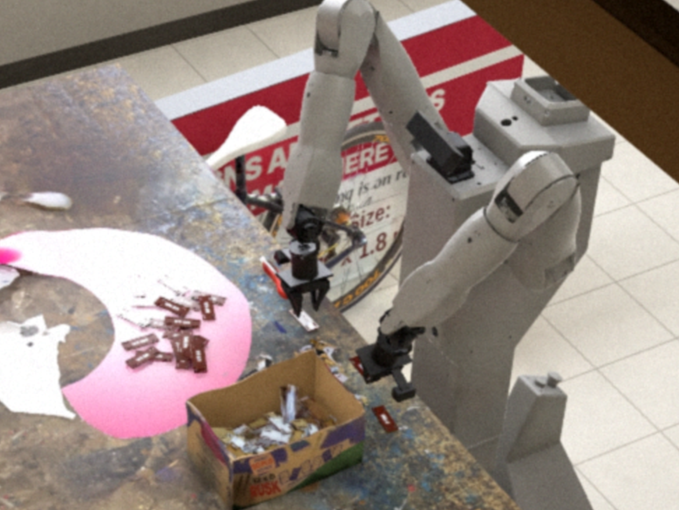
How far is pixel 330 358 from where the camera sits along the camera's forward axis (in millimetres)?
4372

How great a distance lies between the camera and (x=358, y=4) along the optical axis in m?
4.20

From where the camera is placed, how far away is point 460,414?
4.62 m

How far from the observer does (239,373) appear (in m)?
4.33

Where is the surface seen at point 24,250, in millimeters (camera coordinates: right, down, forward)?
(-719, -10, 4621)

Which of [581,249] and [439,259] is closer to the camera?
[439,259]

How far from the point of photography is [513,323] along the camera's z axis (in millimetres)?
4533

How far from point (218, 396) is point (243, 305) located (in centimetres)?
46.0

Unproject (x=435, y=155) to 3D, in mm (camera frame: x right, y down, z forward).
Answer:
(196, -203, 4163)

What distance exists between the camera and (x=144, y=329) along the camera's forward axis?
14.539 feet

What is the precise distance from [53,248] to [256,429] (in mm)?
762

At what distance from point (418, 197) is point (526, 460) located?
90.8 centimetres

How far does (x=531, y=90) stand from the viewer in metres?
4.28

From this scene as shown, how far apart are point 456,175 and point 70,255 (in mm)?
956

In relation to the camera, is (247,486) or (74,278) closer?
(247,486)

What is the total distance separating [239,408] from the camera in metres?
4.15

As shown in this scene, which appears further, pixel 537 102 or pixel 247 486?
pixel 537 102
